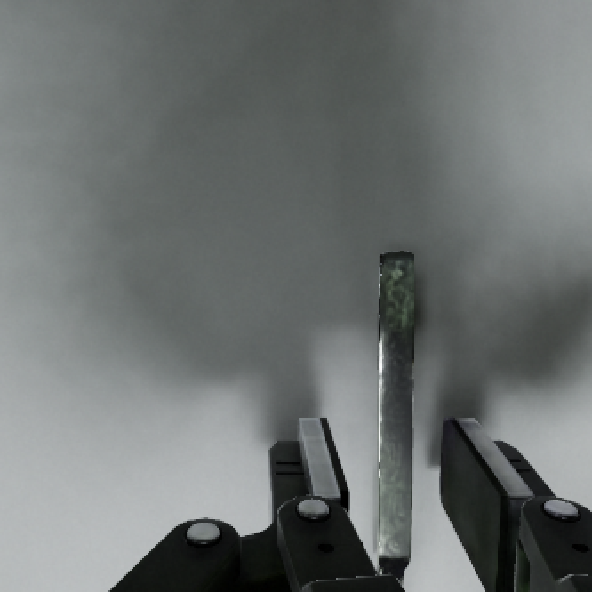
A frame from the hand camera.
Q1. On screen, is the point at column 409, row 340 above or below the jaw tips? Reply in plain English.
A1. In the image, the point at column 409, row 340 is above the jaw tips.

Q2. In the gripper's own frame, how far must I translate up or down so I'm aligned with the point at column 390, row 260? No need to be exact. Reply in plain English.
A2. The gripper's vertical error to the point at column 390, row 260, expressed in its own frame, is 2 inches up.

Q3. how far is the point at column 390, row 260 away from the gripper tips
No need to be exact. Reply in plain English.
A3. The point at column 390, row 260 sits 2 inches from the gripper's fingertips.

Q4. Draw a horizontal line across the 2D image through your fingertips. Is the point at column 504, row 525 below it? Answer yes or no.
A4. Yes.

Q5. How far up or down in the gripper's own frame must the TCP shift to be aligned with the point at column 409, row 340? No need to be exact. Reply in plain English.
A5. In the end effector's frame, the vertical correction needed to align with the point at column 409, row 340 is 1 inch up.

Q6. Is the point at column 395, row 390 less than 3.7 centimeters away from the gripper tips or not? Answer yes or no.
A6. Yes

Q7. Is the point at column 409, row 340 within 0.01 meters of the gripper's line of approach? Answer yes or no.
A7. No

